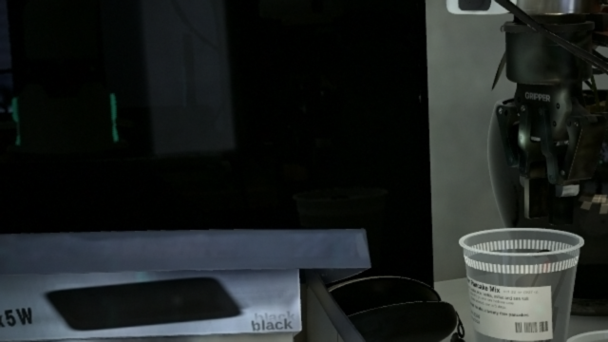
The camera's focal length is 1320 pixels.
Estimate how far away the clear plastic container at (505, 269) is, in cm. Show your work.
Physical span ≈ 9.6 cm
Edge pixels: (468, 285), (573, 285)
Apparent span = 573 − 468 = 105 px
Depth = focal length × physical span ÷ apparent span = 1320 × 9.6 ÷ 105 = 120.7 cm
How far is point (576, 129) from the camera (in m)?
1.104
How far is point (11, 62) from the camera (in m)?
1.222
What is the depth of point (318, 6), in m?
1.343
